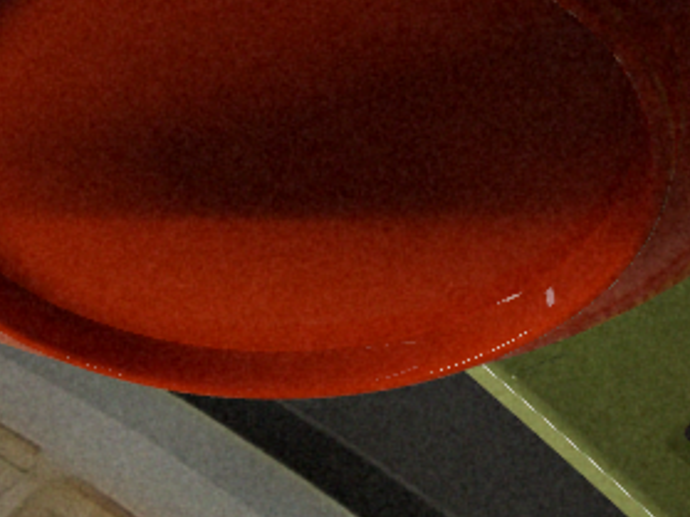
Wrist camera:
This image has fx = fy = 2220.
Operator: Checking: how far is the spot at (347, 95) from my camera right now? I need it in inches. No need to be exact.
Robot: 7
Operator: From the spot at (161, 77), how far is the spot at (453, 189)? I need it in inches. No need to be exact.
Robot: 1
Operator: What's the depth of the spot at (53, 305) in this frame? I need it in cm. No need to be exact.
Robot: 21
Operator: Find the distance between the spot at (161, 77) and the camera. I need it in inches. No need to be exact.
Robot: 7
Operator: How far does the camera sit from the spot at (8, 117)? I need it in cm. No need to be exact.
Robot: 19
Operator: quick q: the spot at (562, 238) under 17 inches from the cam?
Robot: yes
